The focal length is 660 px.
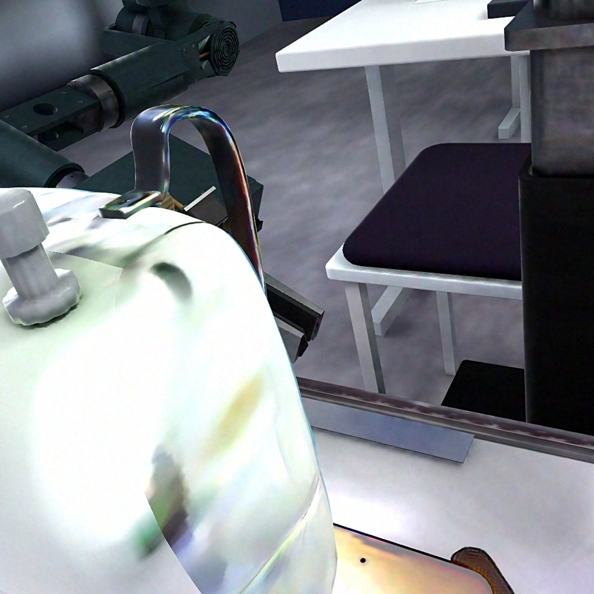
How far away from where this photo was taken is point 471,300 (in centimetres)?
175.6

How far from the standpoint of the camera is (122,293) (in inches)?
5.65

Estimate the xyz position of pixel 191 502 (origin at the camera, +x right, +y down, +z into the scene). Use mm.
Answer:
(-24, 47, 152)

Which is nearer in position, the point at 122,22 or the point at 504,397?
the point at 122,22

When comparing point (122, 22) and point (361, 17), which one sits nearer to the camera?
point (122, 22)

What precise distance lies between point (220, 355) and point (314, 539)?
0.260 feet

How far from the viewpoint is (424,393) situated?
1.50 meters

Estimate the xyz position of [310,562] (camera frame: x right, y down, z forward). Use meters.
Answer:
(0.004, 0.082, 0.201)

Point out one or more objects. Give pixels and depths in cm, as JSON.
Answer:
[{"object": "seat", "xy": [451, 202], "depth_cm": 103.3}]

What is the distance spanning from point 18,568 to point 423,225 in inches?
34.98

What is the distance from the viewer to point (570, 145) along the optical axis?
1.595 feet

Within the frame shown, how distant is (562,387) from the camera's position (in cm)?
60.3

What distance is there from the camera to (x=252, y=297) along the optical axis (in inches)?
6.75

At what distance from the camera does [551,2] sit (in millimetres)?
451

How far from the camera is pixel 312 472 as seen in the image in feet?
0.67

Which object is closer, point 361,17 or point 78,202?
point 78,202

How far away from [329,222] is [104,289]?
219.2 centimetres

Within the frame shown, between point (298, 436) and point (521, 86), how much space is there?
186.2 centimetres
